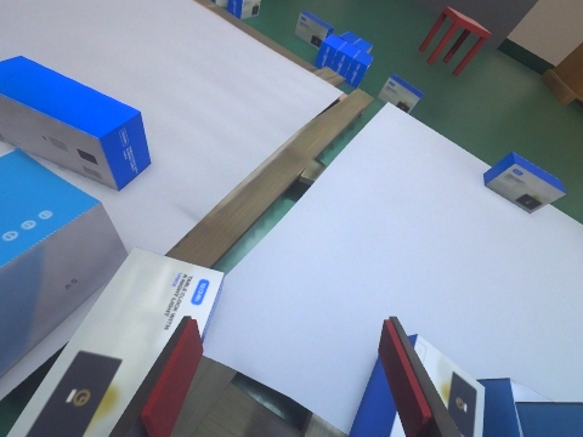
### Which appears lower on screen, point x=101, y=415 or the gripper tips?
point x=101, y=415

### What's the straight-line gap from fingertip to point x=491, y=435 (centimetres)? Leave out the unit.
33.2

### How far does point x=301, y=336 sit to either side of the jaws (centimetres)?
0.8 to the right

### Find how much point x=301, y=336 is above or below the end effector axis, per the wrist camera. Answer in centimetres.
17.4 down

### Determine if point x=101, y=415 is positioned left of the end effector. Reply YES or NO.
YES

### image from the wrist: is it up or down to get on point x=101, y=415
down

